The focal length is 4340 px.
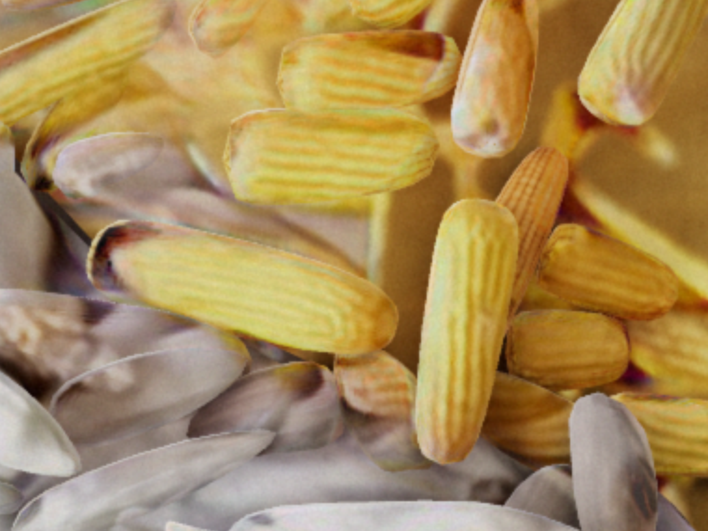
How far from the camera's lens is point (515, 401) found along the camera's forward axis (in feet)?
8.68

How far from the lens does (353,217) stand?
2.73 meters

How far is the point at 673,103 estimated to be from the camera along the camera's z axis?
2773 mm

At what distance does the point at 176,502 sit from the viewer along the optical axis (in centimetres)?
263.9

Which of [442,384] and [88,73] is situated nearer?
[442,384]

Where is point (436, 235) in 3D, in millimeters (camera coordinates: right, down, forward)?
(52, -19, 2745)

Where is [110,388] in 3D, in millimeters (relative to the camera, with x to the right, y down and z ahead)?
(-148, 75, 2644)

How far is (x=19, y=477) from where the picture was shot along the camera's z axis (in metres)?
2.64

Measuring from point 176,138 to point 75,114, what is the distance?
7.2cm

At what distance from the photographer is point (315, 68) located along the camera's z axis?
106.76 inches

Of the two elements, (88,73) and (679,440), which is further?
(88,73)

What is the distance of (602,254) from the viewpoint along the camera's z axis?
8.843 ft

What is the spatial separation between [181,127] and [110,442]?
0.24 metres

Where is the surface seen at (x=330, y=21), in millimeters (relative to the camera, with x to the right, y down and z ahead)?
(-15, -155, 2766)

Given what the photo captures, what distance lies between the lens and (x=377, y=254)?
2.73m

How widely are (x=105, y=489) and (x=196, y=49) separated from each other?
33.4 cm

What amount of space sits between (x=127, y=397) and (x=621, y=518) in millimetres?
320

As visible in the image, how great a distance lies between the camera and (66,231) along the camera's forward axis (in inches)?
109.55

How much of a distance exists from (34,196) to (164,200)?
0.315 feet

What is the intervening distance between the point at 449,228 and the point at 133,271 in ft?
0.66
